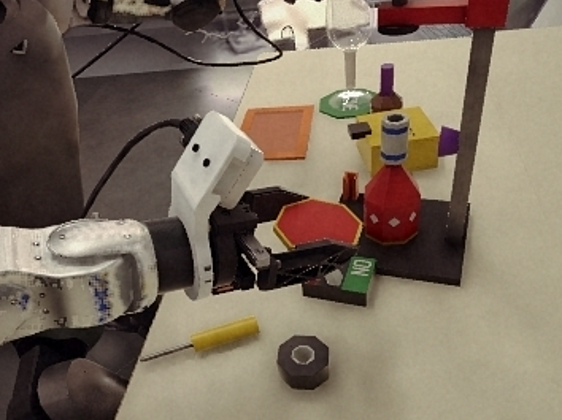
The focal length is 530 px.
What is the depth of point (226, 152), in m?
0.30
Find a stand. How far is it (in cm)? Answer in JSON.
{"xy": [434, 241], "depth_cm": 55.5}
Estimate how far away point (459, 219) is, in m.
0.53
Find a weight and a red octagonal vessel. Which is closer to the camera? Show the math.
Weight: pixel (316, 371), depth ≈ 44.2 cm
Red octagonal vessel: pixel (392, 225), depth ≈ 54.5 cm
Comparison: 44.2 < 54.5
Closer to the camera: weight
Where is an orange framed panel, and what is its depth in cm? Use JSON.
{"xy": [289, 130], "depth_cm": 79.9}
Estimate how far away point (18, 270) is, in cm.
29.3
